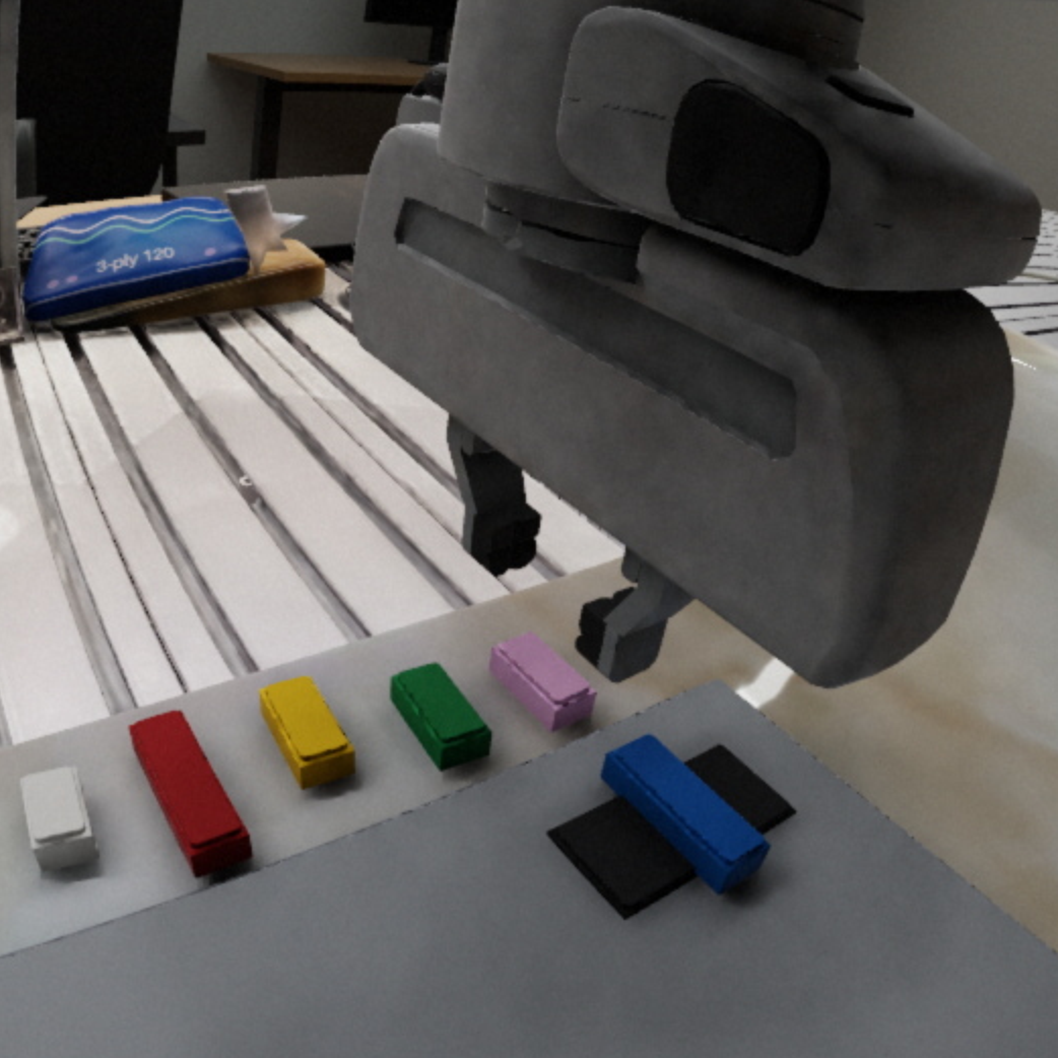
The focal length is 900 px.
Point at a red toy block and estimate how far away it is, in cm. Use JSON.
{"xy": [206, 805], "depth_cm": 19.5}
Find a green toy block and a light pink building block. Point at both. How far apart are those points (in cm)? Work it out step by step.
Green toy block: at (447, 738), depth ~ 23.3 cm
Light pink building block: at (508, 660), depth ~ 26.8 cm
Difference across the image ~ 2.0 cm
Depth difference = 26.8 - 23.3 = 3.5 cm
Total distance = sqrt(difference across the image**2 + depth difference**2) = sqrt(2.0**2 + 3.5**2) = 4.0 cm
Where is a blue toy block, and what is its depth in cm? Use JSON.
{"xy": [711, 827], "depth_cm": 21.6}
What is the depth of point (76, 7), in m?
0.949
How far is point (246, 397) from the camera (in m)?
0.410
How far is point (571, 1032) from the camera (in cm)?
17.2
